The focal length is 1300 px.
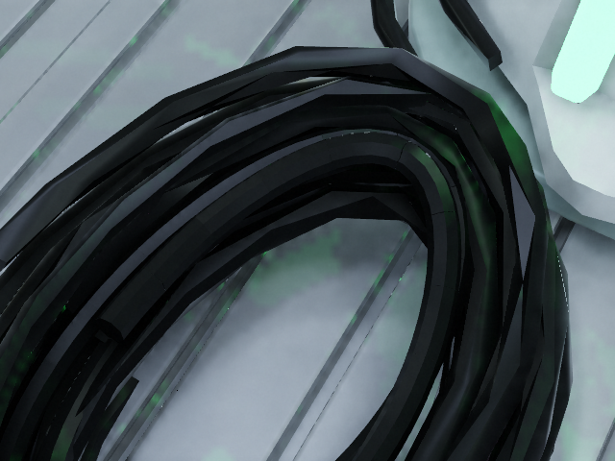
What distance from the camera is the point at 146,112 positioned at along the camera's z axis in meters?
0.269

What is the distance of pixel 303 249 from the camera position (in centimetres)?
29.9

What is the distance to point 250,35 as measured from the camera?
341 millimetres

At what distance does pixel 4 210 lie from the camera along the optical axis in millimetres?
311

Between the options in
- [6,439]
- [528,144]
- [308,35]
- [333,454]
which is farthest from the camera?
[308,35]

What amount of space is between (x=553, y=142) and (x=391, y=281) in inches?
1.92

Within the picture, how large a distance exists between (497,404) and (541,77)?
0.302 ft

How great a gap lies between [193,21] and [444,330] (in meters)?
0.132

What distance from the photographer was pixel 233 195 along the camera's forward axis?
0.263 meters

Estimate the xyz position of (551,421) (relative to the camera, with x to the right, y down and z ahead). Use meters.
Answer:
(0.046, 0.036, 0.243)

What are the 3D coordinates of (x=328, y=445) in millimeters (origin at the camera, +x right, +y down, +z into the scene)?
(4, 44, 269)

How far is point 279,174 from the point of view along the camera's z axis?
26.3cm

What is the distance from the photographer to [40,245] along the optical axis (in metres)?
0.263

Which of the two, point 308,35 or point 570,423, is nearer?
point 570,423

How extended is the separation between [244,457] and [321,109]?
0.244 feet

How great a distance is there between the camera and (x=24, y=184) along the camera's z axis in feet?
1.037

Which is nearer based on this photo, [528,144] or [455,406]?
[455,406]
